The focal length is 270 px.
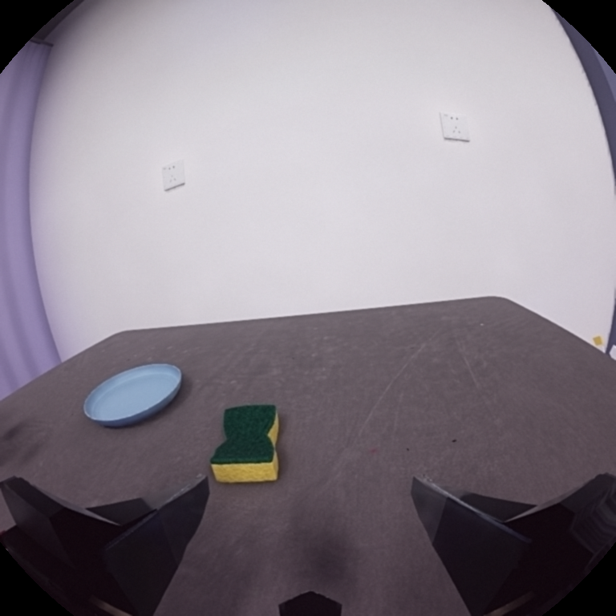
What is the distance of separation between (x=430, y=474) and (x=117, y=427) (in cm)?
42.3

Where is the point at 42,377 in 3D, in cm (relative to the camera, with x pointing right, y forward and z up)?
(-79.6, 49.3, -20.8)

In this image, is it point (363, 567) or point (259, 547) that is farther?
point (259, 547)

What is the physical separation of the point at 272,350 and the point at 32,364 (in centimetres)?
147.3

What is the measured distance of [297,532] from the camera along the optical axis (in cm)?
16.2

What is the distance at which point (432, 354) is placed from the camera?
422mm

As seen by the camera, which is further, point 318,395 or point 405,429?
point 318,395

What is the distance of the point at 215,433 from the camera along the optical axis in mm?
302

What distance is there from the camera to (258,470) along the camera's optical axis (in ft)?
0.717

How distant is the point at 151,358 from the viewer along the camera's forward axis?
22.83 inches

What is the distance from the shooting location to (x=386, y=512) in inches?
6.64

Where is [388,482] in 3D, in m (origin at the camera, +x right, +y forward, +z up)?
(0.074, 0.201, -0.160)

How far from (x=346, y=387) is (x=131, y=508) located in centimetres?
34.5

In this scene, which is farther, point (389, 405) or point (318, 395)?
point (318, 395)

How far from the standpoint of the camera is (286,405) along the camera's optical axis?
1.151 feet

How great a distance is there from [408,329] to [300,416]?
333 mm

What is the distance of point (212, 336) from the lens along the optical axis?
688mm

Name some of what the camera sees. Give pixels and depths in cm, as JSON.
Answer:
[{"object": "blue plate", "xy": [147, 385], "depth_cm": 43.2}]
